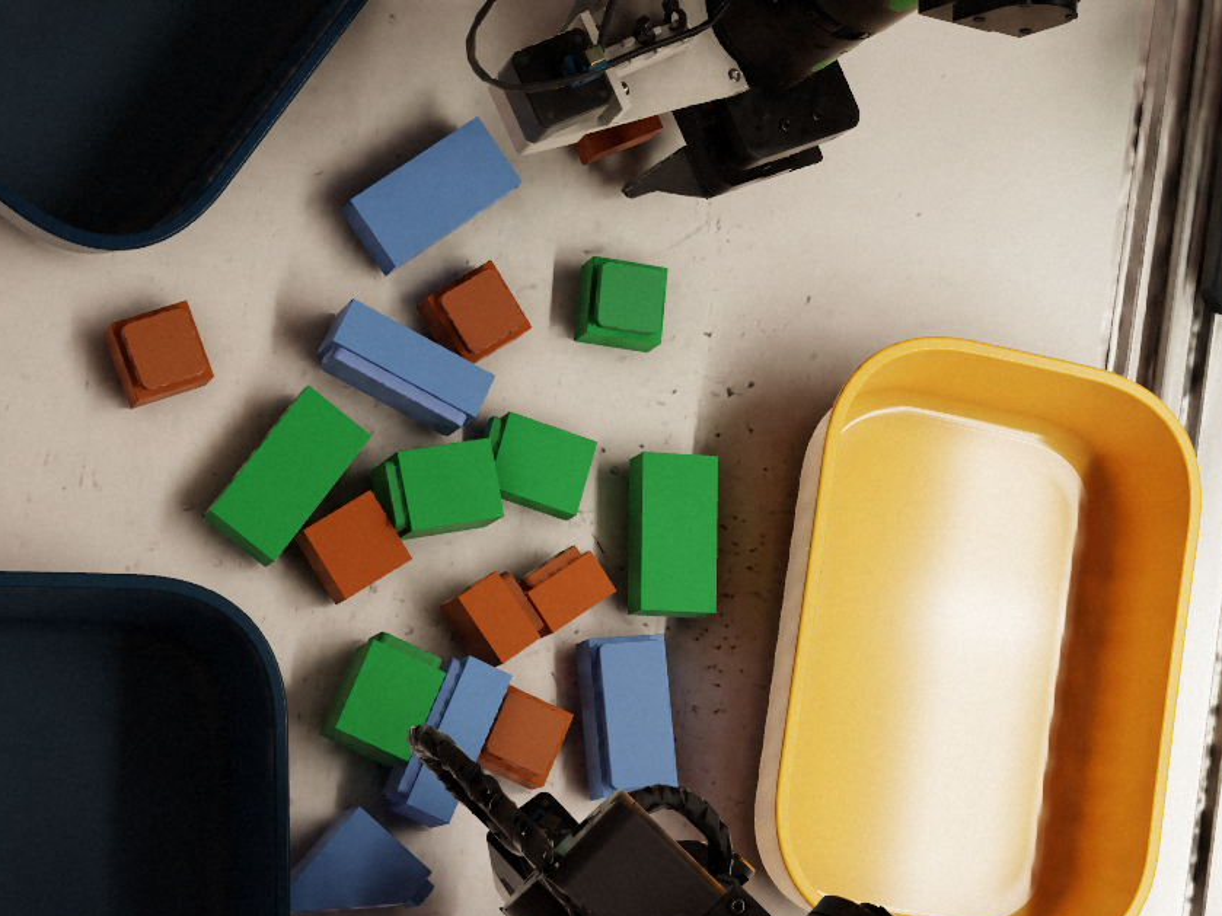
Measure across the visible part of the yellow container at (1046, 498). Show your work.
Physical size ≈ 16.4 cm
Endpoints: (779, 622), (1179, 678)
Size in the image = √((1179 - 779)² + (678 - 622)²) = 404 px
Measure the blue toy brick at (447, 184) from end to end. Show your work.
Physical size ≈ 6.6 cm
Endpoints: (362, 241), (500, 150)
Size in the image = √((500 - 362)² + (241 - 150)²) = 165 px
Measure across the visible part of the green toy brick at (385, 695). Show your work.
Physical size ≈ 5.0 cm
Endpoints: (360, 754), (409, 642)
Size in the image = √((409 - 360)² + (754 - 642)²) = 122 px
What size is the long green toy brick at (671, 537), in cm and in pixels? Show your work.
Physical size ≈ 6.6 cm
Endpoints: (671, 617), (673, 452)
Size in the image = √((673 - 671)² + (617 - 452)²) = 165 px
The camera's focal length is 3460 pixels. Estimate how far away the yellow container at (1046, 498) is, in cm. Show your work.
Distance from the camera = focal length · physical size / size in the image = 3460 · 16.4 / 404 = 140.5 cm
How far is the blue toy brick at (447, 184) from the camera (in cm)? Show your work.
Distance from the camera = focal length · physical size / size in the image = 3460 · 6.6 / 165 = 138.4 cm
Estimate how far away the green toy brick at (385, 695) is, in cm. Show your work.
Distance from the camera = focal length · physical size / size in the image = 3460 · 5.0 / 122 = 141.8 cm
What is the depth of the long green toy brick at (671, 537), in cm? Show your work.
Distance from the camera = focal length · physical size / size in the image = 3460 · 6.6 / 165 = 138.4 cm
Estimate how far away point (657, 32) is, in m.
1.275
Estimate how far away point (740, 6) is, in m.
1.290
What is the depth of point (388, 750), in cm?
133.8
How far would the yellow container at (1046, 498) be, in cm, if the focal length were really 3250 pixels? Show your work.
Distance from the camera = focal length · physical size / size in the image = 3250 · 16.4 / 404 = 131.9 cm
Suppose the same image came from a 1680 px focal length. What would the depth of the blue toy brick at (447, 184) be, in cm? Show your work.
Distance from the camera = focal length · physical size / size in the image = 1680 · 6.6 / 165 = 67.2 cm
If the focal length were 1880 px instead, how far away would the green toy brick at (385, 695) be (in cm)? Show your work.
Distance from the camera = focal length · physical size / size in the image = 1880 · 5.0 / 122 = 77.0 cm
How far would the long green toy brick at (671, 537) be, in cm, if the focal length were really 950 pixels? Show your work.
Distance from the camera = focal length · physical size / size in the image = 950 · 6.6 / 165 = 38.0 cm
